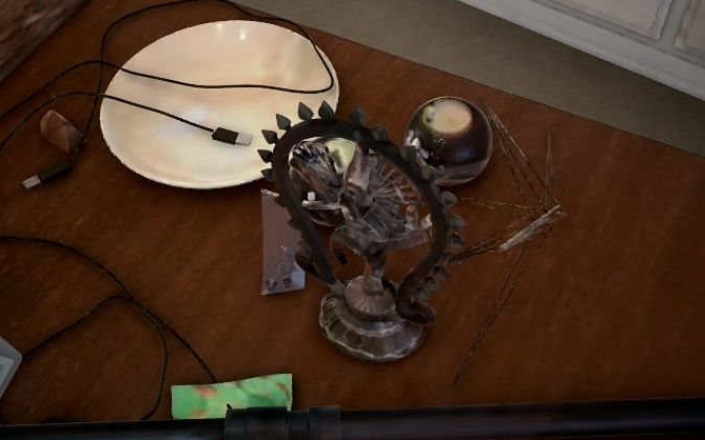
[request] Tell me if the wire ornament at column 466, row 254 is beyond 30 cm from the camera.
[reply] yes
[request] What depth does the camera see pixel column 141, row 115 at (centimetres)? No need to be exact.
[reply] 74 cm
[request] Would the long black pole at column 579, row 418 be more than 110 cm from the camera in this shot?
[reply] no
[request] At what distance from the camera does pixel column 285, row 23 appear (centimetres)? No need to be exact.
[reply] 83 cm
